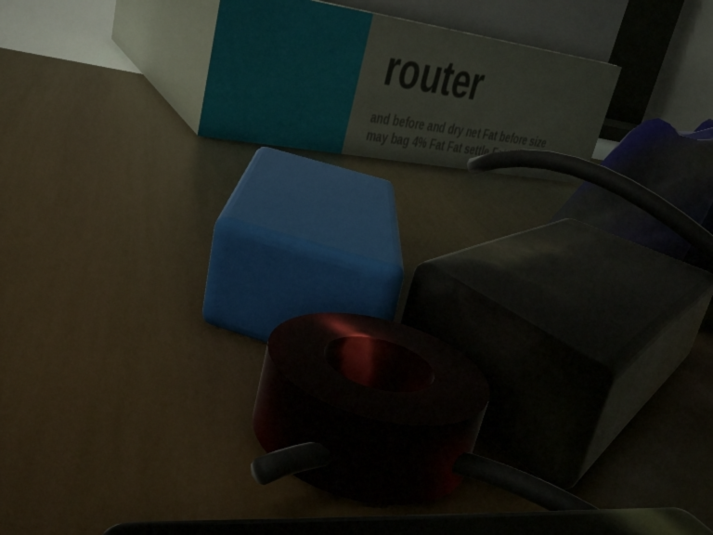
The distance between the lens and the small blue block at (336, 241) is 20.7cm.
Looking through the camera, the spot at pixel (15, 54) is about 48.1cm away.
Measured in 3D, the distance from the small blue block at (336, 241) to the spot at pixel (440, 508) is 7.2cm.
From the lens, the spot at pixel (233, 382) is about 19.2cm away.
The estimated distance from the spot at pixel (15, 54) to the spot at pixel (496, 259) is 36.9cm.
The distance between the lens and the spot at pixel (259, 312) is 21.0cm.
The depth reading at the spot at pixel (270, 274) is 20.6cm.
